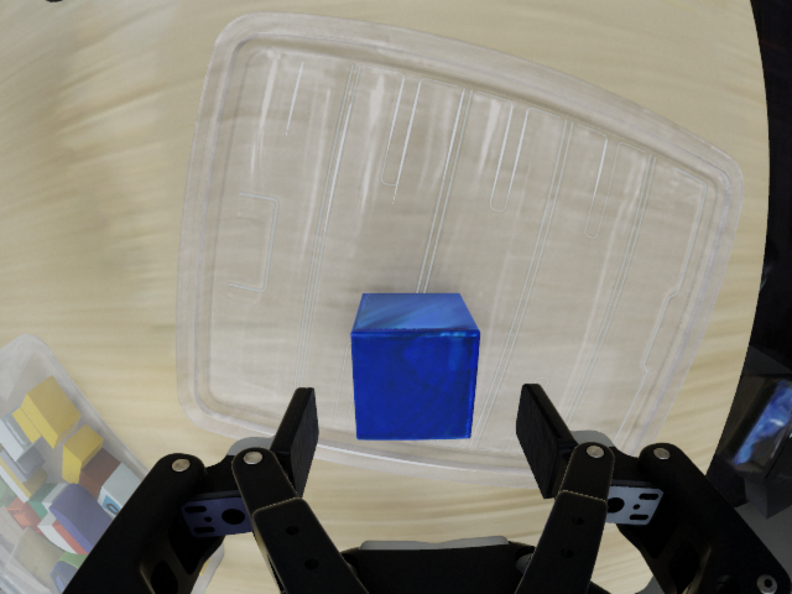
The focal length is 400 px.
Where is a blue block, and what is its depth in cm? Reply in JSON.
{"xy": [392, 349], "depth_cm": 14.8}
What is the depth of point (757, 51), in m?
0.151
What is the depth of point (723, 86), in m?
0.162
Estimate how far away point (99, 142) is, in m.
0.175
